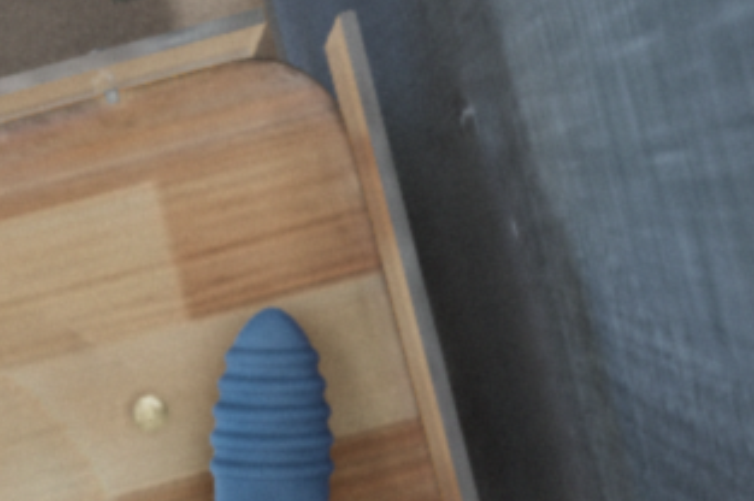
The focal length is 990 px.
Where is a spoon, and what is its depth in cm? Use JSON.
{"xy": [280, 494], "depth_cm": 18.6}
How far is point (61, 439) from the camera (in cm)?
20.2
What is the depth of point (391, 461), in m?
0.204
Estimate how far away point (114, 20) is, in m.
0.710
